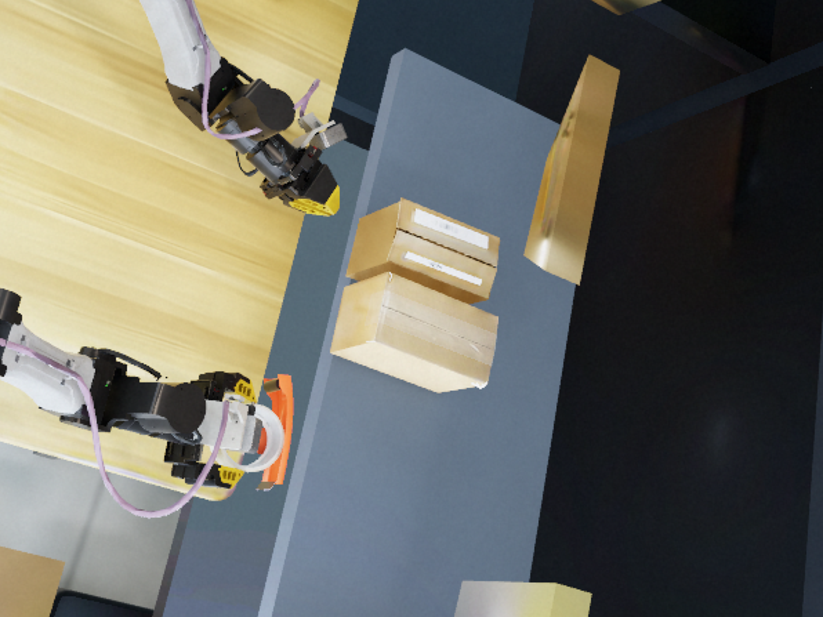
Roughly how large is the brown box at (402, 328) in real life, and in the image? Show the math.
Physical size ≈ 23.3 cm
Endpoints: (339, 305), (492, 361)
Size in the image = √((492 − 339)² + (361 − 305)²) = 163 px
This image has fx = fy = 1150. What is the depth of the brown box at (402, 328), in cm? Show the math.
Depth = focal length × physical size ÷ size in the image = 1150 × 23.3 ÷ 163 = 164.4 cm
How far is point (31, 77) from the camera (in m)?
1.569
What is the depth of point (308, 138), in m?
1.578
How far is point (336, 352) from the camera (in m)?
1.637
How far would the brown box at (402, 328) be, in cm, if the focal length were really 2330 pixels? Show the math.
Depth = focal length × physical size ÷ size in the image = 2330 × 23.3 ÷ 163 = 333.1 cm
